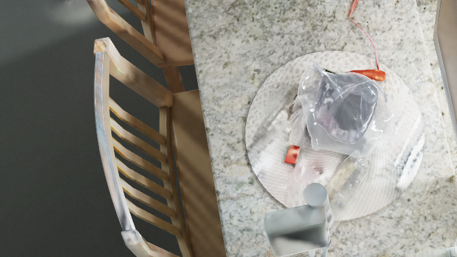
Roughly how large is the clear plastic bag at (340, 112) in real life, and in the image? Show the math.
Actual span ~ 19.7 cm
Opposite edges: (300, 101), (391, 126)
Apparent span = sqrt((391 - 300)**2 + (126 - 101)**2) = 94 px
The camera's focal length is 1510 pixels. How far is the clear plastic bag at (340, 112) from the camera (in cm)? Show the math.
Depth = focal length * actual span / apparent span = 1510 * 19.7 / 94 = 316.5 cm
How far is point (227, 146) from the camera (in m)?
3.231
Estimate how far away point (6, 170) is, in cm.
428.1
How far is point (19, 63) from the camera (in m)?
4.390
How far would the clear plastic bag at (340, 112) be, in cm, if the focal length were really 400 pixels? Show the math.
Depth = focal length * actual span / apparent span = 400 * 19.7 / 94 = 83.8 cm
